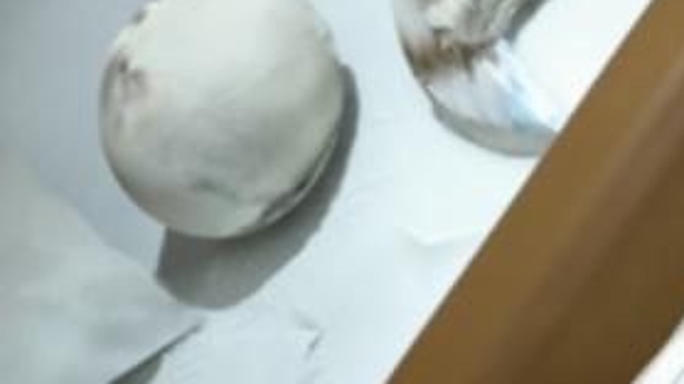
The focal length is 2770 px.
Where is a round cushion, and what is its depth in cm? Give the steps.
Location: (190, 99)
Edge pixels: (98, 103), (342, 103)
Size in pixels = 342 − 98 = 244 px
Physical size ≈ 28.3 cm
Depth = focal length × physical size / size in pixels = 2770 × 28.3 / 244 = 321.3 cm
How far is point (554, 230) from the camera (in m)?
2.613
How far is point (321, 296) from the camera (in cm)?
318.4
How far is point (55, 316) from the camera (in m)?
3.398
